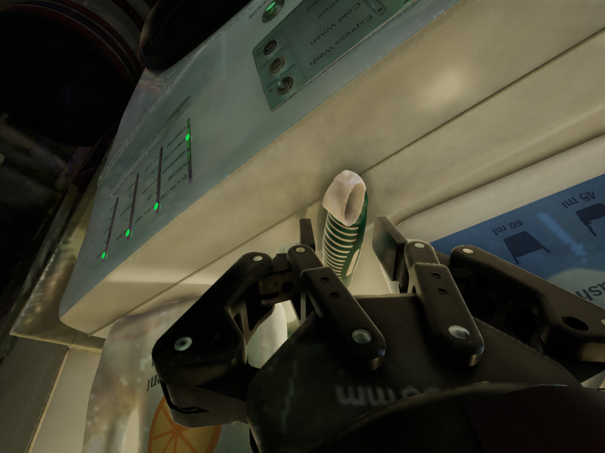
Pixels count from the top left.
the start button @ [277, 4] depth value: 17.5 centimetres.
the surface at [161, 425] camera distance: 16.9 centimetres.
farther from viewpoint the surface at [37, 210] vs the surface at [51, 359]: The surface at [37, 210].
